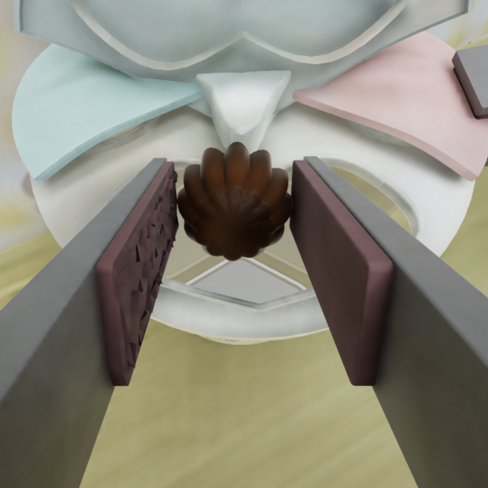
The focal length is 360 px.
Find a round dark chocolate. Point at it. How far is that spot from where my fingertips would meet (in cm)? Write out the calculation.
Where the fingertips would meet: pixel (235, 195), depth ≈ 9.8 cm
Round dark chocolate: pixel (226, 216), depth ≈ 7.8 cm
Ahead = object depth - fingertip depth = 7.8 - 9.8 = -2.0 cm
Right of the fingertips ≈ -0.2 cm
Down from the fingertips ≈ 0.5 cm
Total distance = √(ahead² + right² + down²) = √((-2.0)² + (-0.2)² + 0.5²) = 2.1 cm
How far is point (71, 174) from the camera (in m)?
0.104
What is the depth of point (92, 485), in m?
0.186
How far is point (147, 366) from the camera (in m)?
0.210
